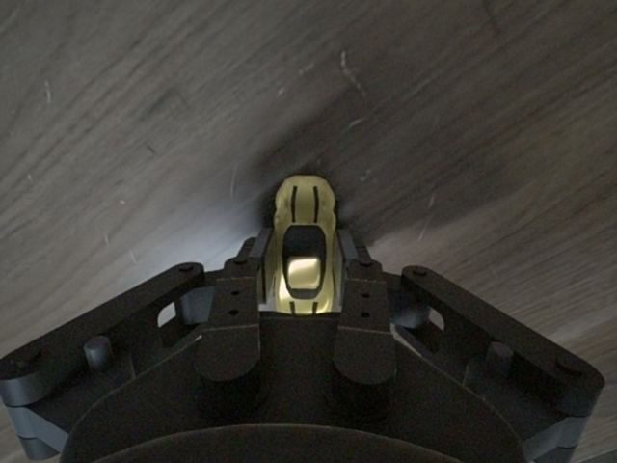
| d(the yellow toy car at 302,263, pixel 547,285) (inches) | 5.3 |
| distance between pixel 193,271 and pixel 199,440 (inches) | 3.4 |
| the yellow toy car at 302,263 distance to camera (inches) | 5.6 |
